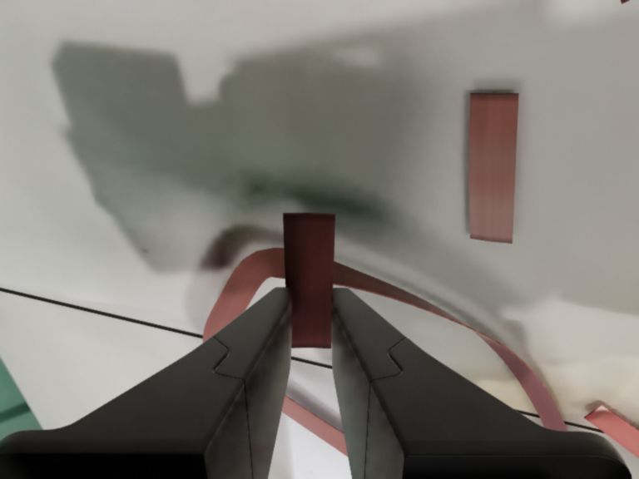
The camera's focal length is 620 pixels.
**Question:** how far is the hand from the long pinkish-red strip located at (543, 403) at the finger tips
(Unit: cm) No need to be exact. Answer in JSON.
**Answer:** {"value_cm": 11}

